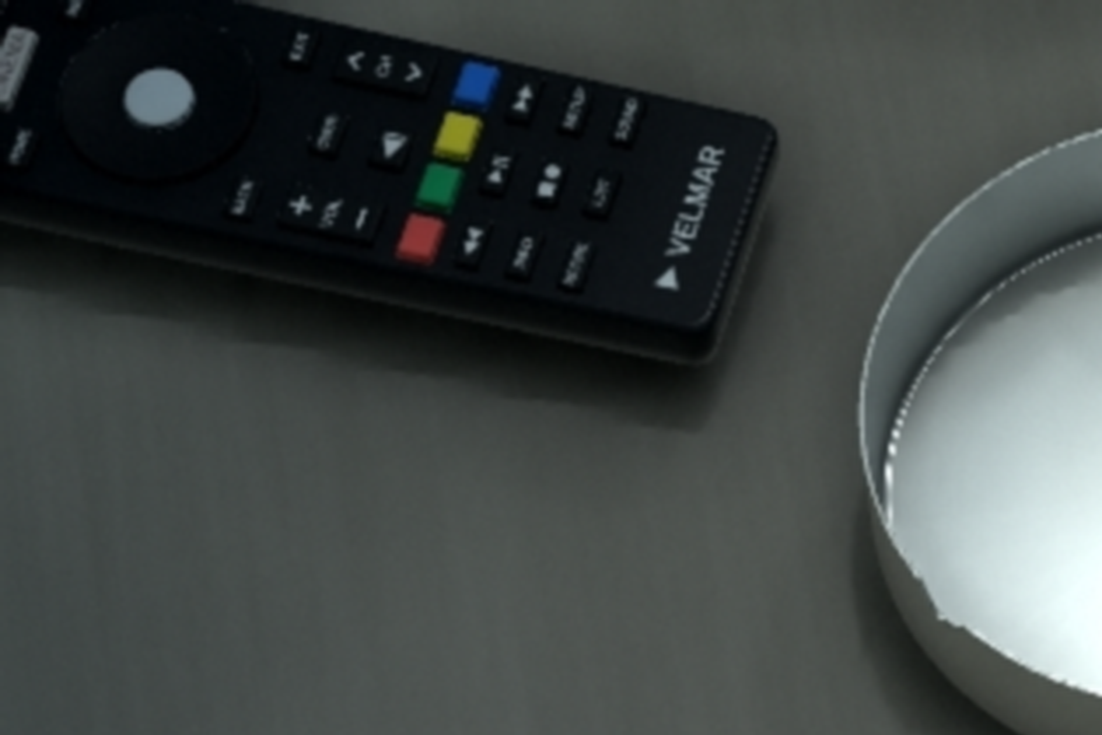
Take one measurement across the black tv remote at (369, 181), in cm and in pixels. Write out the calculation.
Actual size ~ 4.7 cm
Edges: (346, 293), (399, 38)
Apparent size = sqrt((399 - 346)**2 + (293 - 38)**2) = 260 px
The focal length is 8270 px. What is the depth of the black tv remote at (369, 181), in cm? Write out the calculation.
Depth = focal length * actual size / apparent size = 8270 * 4.7 / 260 = 149.5 cm
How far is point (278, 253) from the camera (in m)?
1.403
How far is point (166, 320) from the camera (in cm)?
141.7
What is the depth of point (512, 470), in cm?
140.0
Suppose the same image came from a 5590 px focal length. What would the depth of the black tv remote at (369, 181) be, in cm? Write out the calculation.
Depth = focal length * actual size / apparent size = 5590 * 4.7 / 260 = 101.0 cm
